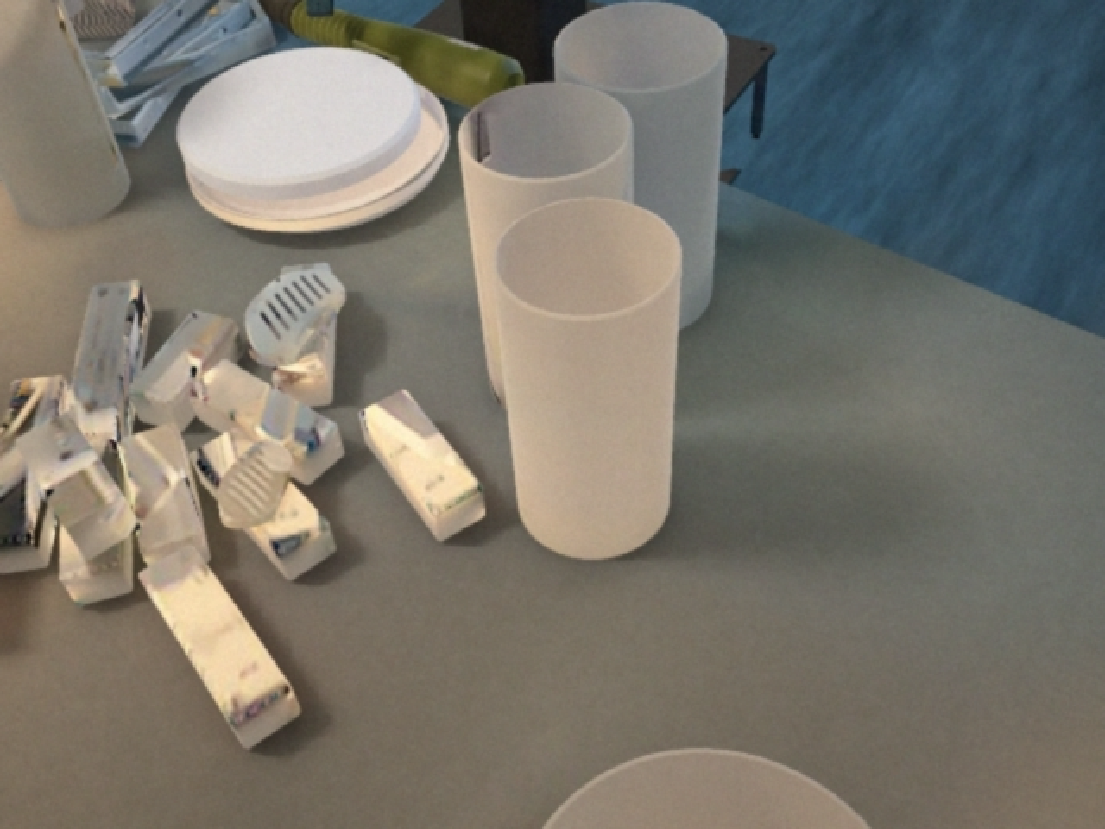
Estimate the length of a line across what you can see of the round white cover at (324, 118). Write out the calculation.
Real size ≈ 16.7 cm
Edge pixels: (178, 143), (419, 103)
Size in pixels = √((419 - 178)² + (143 - 103)²) = 244 px
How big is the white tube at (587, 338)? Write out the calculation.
Real size ≈ 18.2 cm
Edge pixels: (587, 196), (587, 559)
Size in pixels = 559 - 196 = 363 px
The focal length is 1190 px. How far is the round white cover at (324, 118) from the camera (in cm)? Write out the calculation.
Distance = focal length · real size / size in pixels = 1190 · 16.7 / 244 = 81.4 cm
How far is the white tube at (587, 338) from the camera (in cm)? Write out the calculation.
Distance = focal length · real size / size in pixels = 1190 · 18.2 / 363 = 59.7 cm
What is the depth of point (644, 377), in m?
0.519
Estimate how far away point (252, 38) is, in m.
0.960
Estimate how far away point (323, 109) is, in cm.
83.2
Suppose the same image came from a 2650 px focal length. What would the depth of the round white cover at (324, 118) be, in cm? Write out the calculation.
Distance = focal length · real size / size in pixels = 2650 · 16.7 / 244 = 181.4 cm
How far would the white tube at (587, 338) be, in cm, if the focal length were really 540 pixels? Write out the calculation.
Distance = focal length · real size / size in pixels = 540 · 18.2 / 363 = 27.1 cm
